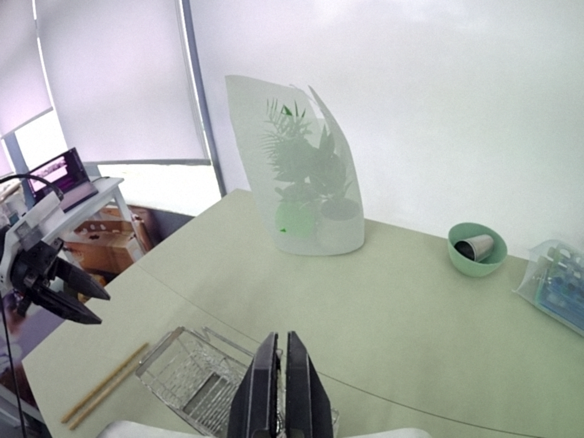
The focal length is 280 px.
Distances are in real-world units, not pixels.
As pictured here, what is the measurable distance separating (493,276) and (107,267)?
1.76 m

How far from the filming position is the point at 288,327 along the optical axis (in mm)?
441

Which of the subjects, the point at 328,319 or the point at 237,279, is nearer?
the point at 328,319

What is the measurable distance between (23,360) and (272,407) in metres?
0.70

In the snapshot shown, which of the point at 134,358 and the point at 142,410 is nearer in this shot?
the point at 142,410

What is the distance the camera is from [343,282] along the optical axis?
20.18 inches

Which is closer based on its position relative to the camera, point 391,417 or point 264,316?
point 391,417

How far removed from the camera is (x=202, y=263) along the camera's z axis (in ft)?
1.95

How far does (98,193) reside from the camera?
1.13 m

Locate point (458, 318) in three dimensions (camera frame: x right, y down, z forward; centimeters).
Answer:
(28.8, 17.3, 40.2)

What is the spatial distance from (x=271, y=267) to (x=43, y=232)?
441 mm

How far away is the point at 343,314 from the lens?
0.45m

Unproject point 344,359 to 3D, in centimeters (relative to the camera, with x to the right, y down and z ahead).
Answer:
(8.0, 21.3, 38.0)

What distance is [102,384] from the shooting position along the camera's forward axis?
0.34m

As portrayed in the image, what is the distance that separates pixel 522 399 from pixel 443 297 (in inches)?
9.49

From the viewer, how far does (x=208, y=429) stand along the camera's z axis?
0.841 ft

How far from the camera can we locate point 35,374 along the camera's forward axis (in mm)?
331
